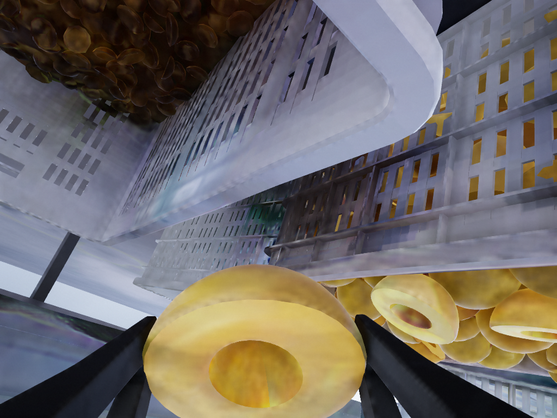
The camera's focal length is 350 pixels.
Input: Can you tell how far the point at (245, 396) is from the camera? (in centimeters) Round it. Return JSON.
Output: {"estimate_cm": 11}
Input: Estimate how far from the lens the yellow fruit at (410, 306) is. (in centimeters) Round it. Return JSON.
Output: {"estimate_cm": 28}
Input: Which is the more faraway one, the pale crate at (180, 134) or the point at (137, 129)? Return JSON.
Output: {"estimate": "point at (137, 129)"}
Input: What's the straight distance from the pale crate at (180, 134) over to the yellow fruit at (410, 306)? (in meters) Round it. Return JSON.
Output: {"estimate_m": 0.30}
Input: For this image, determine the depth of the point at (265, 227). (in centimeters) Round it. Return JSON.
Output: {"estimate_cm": 64}
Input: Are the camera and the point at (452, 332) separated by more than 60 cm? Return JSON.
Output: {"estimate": false}
